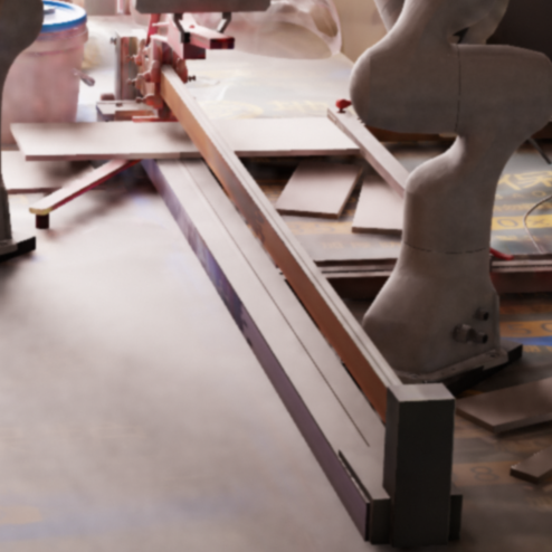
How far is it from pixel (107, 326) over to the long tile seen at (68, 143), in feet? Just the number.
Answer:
2.4
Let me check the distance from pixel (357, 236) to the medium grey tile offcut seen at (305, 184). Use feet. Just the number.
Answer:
0.7
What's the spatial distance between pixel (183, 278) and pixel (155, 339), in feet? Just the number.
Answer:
0.9
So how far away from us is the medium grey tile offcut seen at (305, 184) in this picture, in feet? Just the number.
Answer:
13.3
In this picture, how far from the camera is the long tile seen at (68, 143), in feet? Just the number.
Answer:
13.5
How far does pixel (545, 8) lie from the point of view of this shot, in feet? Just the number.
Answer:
14.6
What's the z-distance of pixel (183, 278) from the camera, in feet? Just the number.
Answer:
11.9
